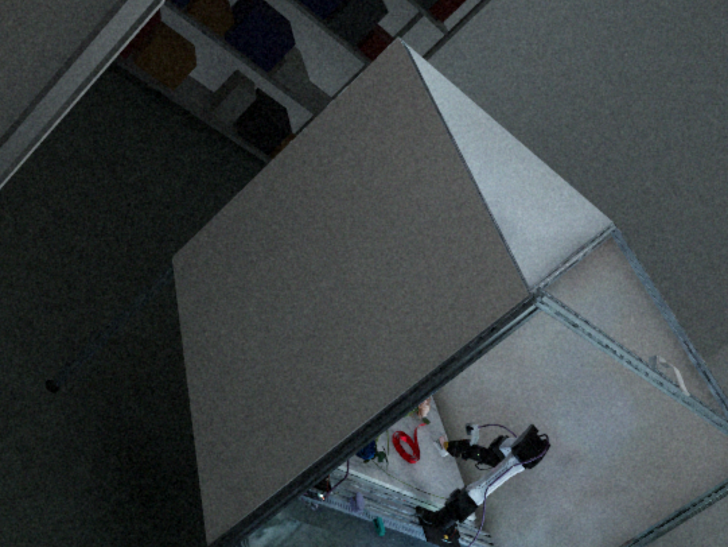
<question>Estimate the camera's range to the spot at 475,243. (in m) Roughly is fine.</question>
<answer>2.1 m.</answer>
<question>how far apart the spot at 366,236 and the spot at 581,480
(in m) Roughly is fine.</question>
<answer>1.3 m.</answer>
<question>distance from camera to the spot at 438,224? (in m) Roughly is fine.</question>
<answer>2.2 m.</answer>
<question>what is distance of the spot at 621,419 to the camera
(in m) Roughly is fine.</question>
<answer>3.1 m.</answer>
